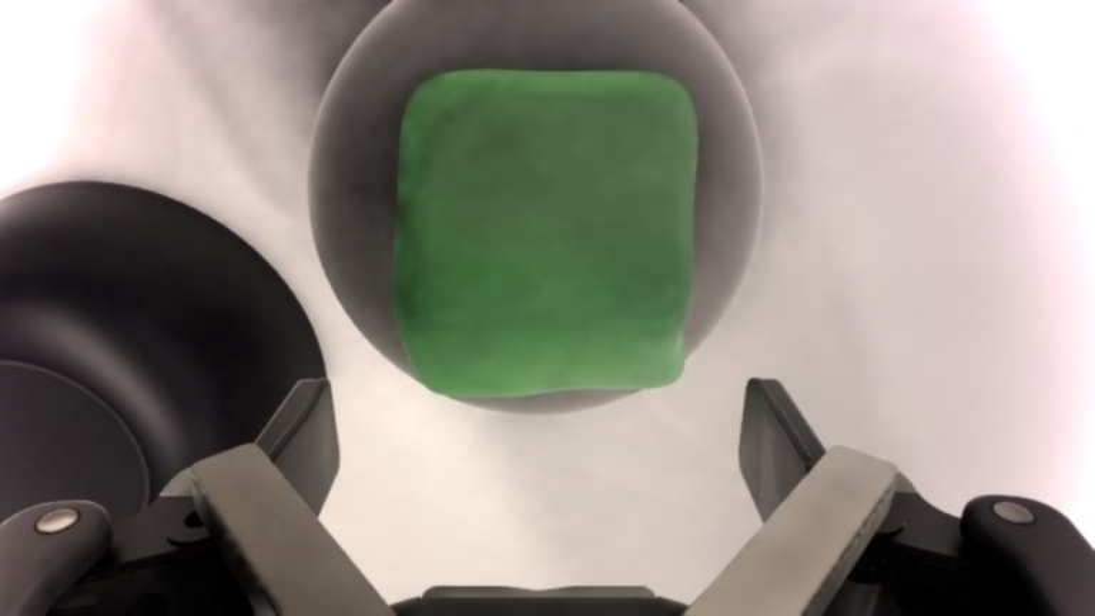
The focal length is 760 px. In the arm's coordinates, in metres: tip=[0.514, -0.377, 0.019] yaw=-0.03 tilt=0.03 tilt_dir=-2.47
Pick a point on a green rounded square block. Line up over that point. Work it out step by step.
Green rounded square block: at (572, 221)
Going straight down, the gripper lands at: (544, 346)
Gap right in the image ≈ 0.007 m
Gap up in the image ≈ 0.030 m
Image right, in the arm's axes = (cos(yaw), sin(yaw)) = (cos(-0.03), sin(-0.03)) = (1.000, -0.030)
Image up, in the arm's axes = (-sin(yaw), cos(yaw)) = (0.030, 1.000)
Move = gap right × image right + gap up × image up = 0.007 × (1.000, -0.030) + 0.030 × (0.030, 1.000) = (0.008, 0.030) m
New position = tip + move = (0.514, -0.377) + (0.008, 0.030) = (0.522, -0.347) m
Length of the move = √(0.008² + 0.030²) = 0.031 m
Lined up before moving (within 0.02 m)? 0.031 ≥ 0.02, so no
